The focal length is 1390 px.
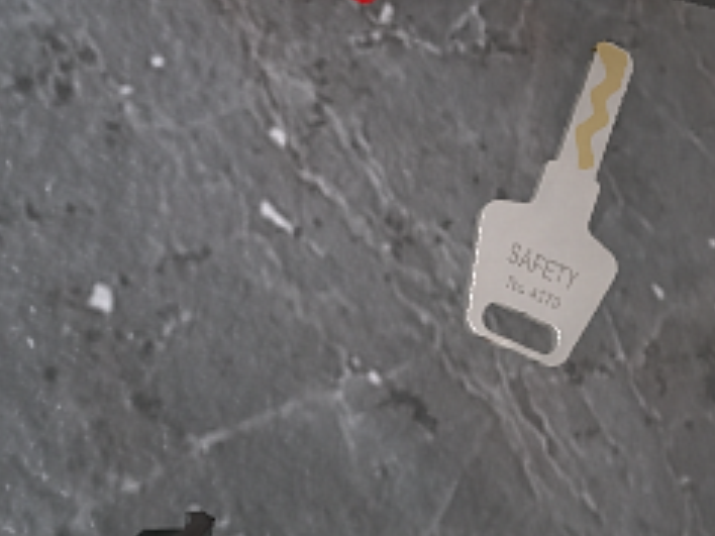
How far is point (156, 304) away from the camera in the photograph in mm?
196

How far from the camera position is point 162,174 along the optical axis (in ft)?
0.651

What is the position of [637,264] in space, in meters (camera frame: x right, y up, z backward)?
(0.044, 0.000, -0.216)

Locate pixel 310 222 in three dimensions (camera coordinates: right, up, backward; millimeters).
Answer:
(-6, 7, -203)

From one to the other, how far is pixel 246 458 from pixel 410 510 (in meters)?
0.024

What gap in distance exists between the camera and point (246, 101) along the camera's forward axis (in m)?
0.203

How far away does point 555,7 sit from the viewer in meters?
0.219

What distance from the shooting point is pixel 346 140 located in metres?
0.206

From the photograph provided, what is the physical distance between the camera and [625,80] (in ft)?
0.712

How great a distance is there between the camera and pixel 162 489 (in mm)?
192

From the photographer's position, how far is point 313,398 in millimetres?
199

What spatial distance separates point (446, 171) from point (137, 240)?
1.81 inches

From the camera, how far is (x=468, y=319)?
204mm

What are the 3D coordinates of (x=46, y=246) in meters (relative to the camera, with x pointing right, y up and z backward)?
(-0.040, 0.003, -0.193)
